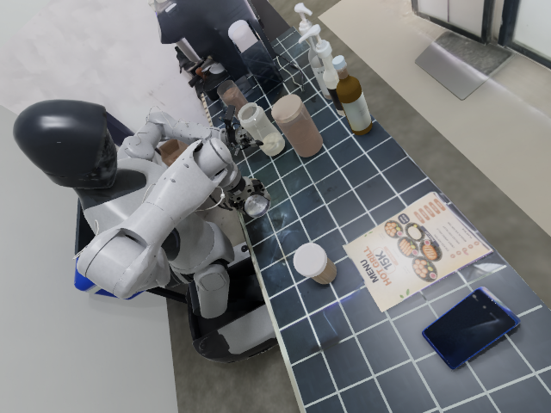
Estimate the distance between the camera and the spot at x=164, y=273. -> 32.6 inches
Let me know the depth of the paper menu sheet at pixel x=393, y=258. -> 32.3 inches
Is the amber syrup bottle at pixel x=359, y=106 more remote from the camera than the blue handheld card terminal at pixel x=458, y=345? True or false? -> true
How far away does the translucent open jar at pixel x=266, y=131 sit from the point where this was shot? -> 42.0 inches
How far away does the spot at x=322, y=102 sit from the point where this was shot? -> 47.7 inches
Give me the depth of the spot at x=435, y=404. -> 25.6 inches
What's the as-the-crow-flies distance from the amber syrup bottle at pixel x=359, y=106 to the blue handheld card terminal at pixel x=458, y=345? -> 27.1 inches
